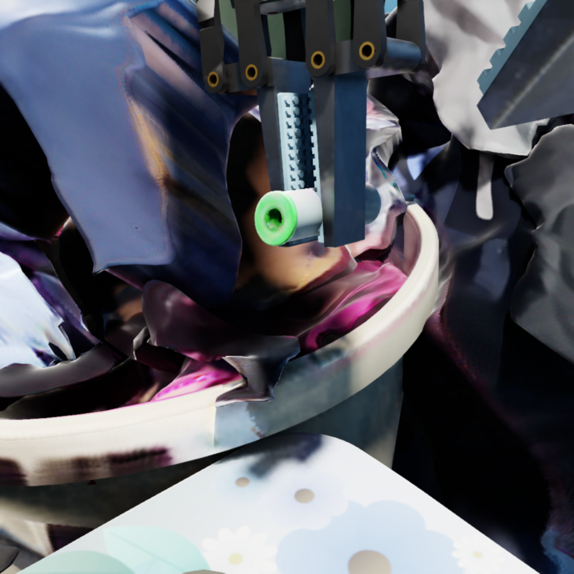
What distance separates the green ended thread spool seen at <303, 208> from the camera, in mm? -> That's 250 mm.
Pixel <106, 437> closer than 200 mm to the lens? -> no
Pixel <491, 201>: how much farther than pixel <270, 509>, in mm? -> Roughly 171 mm.
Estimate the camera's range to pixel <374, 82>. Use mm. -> Looks like 639 mm.
